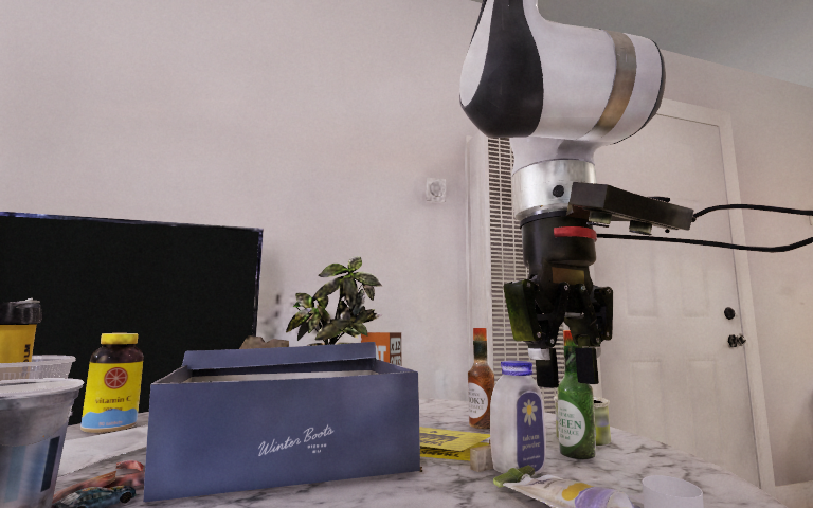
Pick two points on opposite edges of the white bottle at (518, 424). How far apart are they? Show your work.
Actual size ~ 7.0 cm
Opposite edges: (490, 424), (545, 424)
Size in the image = 545 - 490 = 55 px
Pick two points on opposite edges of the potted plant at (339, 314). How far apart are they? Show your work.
Actual size ~ 19.4 cm
Opposite edges: (318, 289), (360, 338)
Size in the image = sqrt((360 - 318)**2 + (338 - 289)**2) = 65 px
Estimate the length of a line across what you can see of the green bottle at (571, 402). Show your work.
Actual size ~ 4.8 cm
Opposite edges: (558, 403), (593, 402)
Size in the image = sqrt((593 - 558)**2 + (403 - 402)**2) = 35 px
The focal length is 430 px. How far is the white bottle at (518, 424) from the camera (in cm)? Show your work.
Depth = focal length * actual size / size in the image = 430 * 7.0 / 55 = 54.7 cm
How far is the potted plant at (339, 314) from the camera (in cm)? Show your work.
Depth = focal length * actual size / size in the image = 430 * 19.4 / 65 = 128.3 cm
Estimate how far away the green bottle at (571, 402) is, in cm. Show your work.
Depth = focal length * actual size / size in the image = 430 * 4.8 / 35 = 59.0 cm
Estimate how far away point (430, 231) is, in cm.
180.3
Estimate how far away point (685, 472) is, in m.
0.551
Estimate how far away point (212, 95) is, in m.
1.615
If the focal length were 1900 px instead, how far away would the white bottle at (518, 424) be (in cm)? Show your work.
Depth = focal length * actual size / size in the image = 1900 * 7.0 / 55 = 241.8 cm
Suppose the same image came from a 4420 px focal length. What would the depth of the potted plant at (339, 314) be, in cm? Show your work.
Depth = focal length * actual size / size in the image = 4420 * 19.4 / 65 = 1319.2 cm
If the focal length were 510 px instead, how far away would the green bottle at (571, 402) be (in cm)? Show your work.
Depth = focal length * actual size / size in the image = 510 * 4.8 / 35 = 69.9 cm
